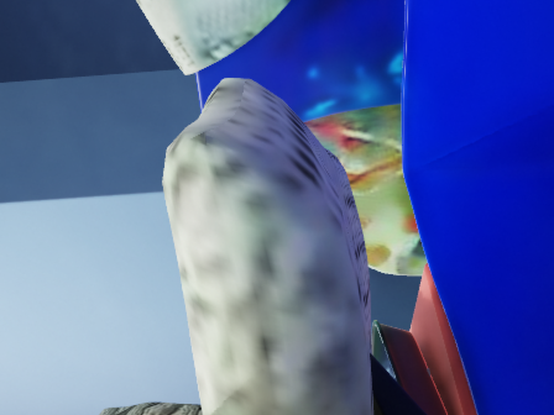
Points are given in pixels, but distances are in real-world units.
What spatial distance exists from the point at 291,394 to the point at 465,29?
482 millimetres

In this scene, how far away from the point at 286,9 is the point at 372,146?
0.640ft

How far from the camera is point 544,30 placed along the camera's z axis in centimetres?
46.0

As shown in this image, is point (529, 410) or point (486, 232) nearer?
point (529, 410)

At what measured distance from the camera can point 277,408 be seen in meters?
0.063

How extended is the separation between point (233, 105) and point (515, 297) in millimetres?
416

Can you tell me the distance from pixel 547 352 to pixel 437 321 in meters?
0.100

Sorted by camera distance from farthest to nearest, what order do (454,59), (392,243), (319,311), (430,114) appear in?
1. (392,243)
2. (430,114)
3. (454,59)
4. (319,311)

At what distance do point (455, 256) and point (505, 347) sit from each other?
102 mm

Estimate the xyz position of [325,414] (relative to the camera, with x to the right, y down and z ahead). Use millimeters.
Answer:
(7, 28, 64)

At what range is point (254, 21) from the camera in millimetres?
486

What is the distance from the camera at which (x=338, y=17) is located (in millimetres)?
498

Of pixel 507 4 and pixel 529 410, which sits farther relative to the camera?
pixel 507 4

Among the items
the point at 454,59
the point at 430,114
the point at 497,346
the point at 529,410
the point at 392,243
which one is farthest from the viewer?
the point at 392,243

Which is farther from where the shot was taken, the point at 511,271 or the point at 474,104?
the point at 474,104

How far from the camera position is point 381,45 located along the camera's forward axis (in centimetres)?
52.2

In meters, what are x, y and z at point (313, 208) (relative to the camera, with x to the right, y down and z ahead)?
(0.005, 0.000, 0.062)

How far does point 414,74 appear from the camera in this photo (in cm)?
49.2

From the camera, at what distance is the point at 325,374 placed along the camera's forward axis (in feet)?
0.205

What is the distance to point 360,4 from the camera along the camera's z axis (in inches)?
19.22

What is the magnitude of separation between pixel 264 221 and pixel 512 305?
1.397 ft

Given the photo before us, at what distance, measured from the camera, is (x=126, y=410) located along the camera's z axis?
2.422 ft

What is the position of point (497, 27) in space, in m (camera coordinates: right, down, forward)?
(0.219, -0.178, 0.459)
